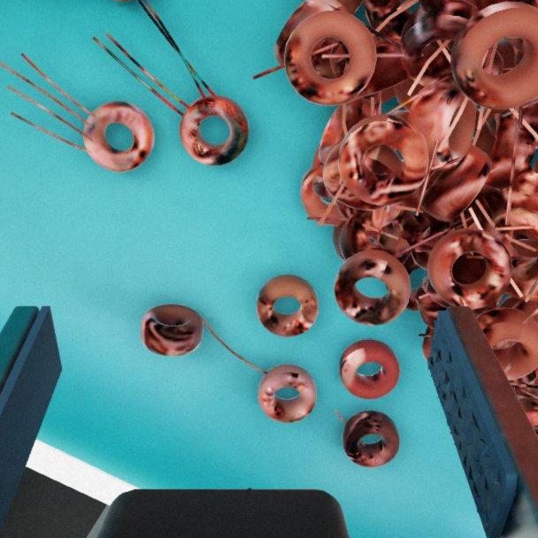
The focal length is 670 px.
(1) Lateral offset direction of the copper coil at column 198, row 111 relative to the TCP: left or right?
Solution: Left
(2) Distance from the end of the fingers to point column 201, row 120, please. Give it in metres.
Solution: Roughly 0.11 m
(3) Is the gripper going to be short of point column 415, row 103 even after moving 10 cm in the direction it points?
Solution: No
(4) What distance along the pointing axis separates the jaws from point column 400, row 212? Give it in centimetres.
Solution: Roughly 9 cm
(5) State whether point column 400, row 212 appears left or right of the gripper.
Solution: Right
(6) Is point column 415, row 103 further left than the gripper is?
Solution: No
